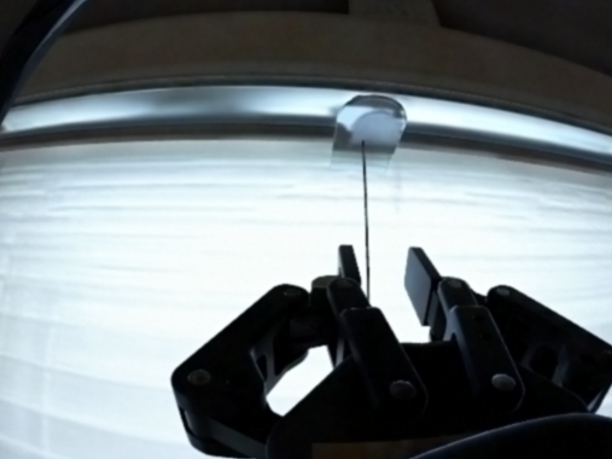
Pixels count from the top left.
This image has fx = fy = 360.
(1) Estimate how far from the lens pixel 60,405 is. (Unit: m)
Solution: 0.161 metres
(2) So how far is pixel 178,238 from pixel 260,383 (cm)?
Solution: 15.4 centimetres
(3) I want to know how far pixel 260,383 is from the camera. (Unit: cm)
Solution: 7.9 centimetres
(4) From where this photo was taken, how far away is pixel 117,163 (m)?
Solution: 0.236 metres
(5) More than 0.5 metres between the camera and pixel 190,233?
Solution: no
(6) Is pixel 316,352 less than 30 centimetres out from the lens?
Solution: yes
